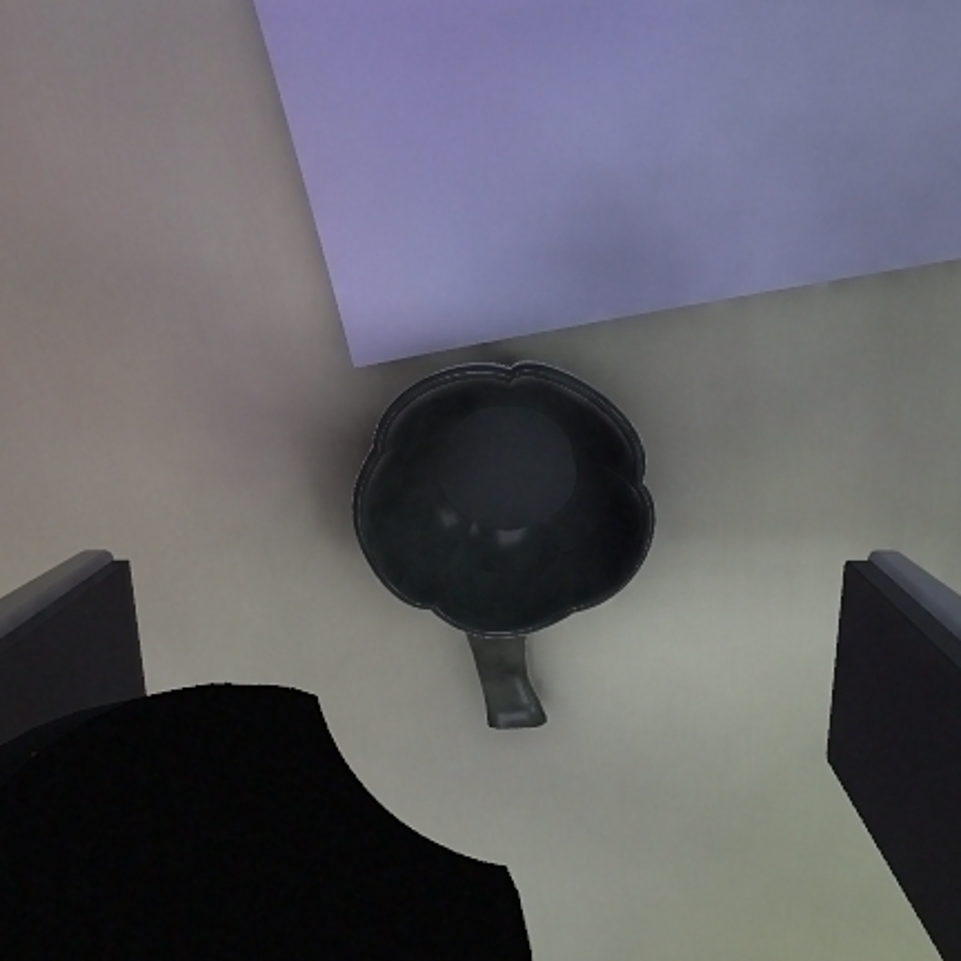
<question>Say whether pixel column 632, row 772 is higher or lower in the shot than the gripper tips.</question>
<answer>lower</answer>
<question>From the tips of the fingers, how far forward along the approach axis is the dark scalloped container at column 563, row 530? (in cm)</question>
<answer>9.7 centimeters</answer>
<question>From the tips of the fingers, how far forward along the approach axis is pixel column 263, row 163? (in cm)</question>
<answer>8.7 centimeters</answer>
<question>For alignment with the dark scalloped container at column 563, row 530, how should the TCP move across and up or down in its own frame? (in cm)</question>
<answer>1.2 centimeters right / 1.3 centimeters down</answer>
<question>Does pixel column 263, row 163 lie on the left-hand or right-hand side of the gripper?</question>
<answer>left</answer>
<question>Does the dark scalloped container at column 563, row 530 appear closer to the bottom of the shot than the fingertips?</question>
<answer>no</answer>
